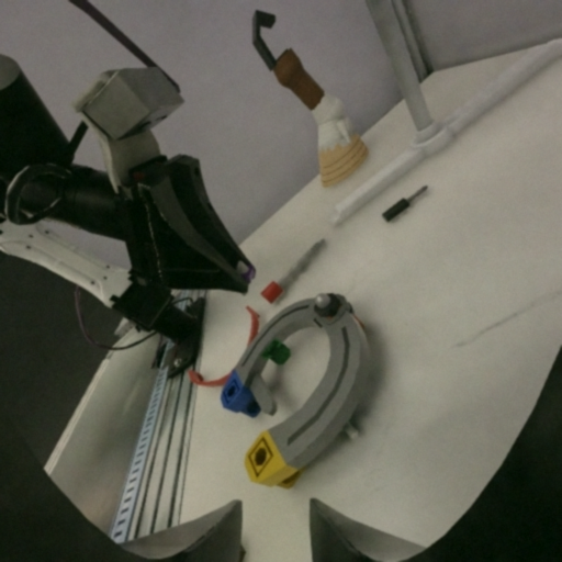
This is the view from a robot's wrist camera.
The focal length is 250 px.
the spot at (472, 138)/the spot at (396, 442) closer to jaws	spot at (396, 442)
the spot at (292, 256) depth along approach from the jaw tips (millimeters)	385
the spot at (292, 256) horizontal side vs hand	right
wrist-cam vertical offset from the gripper axis to the spot at (292, 256) (millimeters)	up 74
